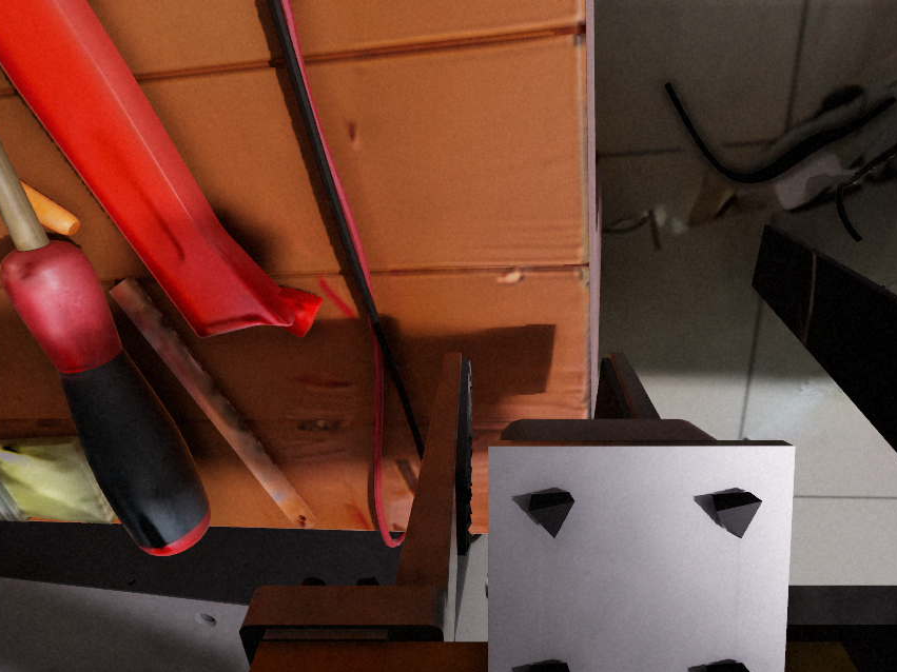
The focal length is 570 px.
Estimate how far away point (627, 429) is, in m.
0.063
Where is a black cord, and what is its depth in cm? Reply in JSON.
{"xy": [776, 165], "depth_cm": 46.3}
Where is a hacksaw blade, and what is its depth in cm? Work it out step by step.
Position in the image: (209, 394)
Opposite edges: (120, 283), (312, 526)
Size in pixels = √((312 - 120)² + (526 - 283)²) = 310 px
Real size ≈ 11.5 cm
Depth = focal length × real size / size in pixels = 570 × 11.5 / 310 = 21.1 cm
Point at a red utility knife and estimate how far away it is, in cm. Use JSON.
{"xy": [172, 219], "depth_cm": 15.6}
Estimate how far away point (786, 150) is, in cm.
46.6
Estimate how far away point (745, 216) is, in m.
0.498
